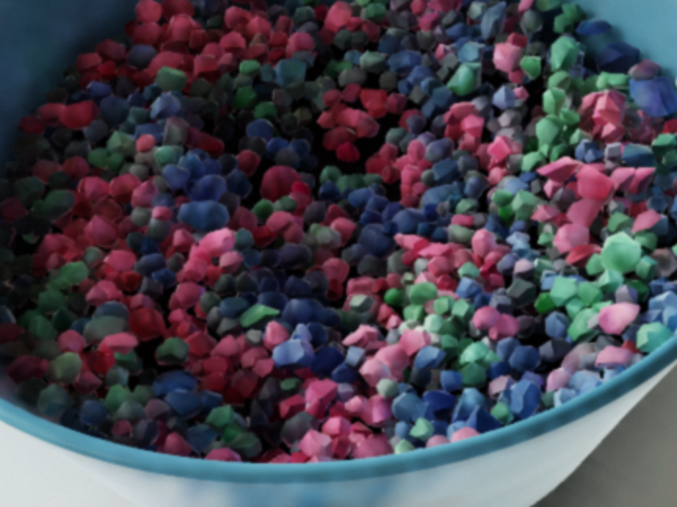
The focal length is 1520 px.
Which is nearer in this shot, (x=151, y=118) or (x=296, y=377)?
(x=296, y=377)

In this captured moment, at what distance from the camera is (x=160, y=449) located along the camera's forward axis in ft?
0.89

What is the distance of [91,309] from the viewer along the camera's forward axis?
303 millimetres

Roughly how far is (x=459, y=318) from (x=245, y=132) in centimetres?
8.0

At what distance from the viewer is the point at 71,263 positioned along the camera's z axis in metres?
0.30

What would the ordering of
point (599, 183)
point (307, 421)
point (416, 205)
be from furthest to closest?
point (416, 205) → point (599, 183) → point (307, 421)

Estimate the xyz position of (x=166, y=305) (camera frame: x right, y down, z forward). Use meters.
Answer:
(-0.034, 0.010, 0.303)

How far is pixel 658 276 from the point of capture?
0.28 m

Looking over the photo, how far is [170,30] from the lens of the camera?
34.2 cm

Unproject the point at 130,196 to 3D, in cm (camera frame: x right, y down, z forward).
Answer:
(-4.3, -1.2, 31.4)

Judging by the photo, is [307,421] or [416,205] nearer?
[307,421]

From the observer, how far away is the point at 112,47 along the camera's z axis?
1.109 ft

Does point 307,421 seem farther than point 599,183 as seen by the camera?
No

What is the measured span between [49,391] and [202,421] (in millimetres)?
28

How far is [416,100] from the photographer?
0.34m

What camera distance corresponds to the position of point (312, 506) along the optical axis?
0.782 feet

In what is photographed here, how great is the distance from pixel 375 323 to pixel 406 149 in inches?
2.14

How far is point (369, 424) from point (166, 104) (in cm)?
9.1

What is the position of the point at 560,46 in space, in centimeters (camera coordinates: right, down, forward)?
(4.7, -4.4, 32.0)

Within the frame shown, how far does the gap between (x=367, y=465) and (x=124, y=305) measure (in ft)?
0.28

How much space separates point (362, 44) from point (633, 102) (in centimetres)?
6.4

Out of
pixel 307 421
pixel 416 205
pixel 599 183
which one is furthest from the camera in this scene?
pixel 416 205

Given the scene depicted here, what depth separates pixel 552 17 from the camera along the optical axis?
0.34 meters
